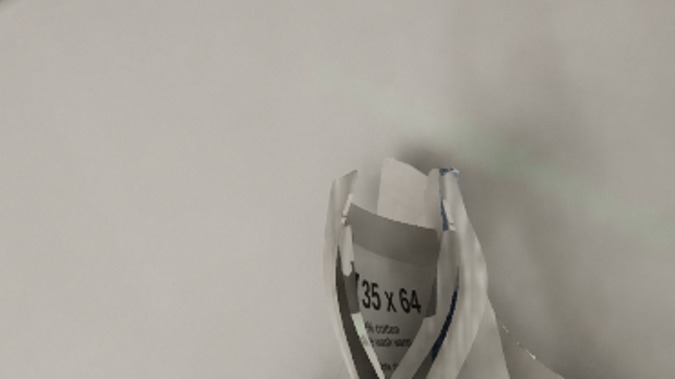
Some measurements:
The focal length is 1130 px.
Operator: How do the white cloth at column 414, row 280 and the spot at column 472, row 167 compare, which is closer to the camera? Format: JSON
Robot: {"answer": "white cloth at column 414, row 280"}
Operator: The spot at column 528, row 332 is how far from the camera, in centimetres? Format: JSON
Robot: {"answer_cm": 30.4}
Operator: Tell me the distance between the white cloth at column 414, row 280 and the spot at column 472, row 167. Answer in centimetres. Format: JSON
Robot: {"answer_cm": 6.7}
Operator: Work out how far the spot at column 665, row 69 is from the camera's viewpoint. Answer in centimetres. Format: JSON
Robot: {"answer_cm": 29.4}
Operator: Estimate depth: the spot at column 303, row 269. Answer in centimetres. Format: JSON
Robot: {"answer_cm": 30.8}
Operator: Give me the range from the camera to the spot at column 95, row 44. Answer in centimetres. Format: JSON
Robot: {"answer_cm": 30.7}
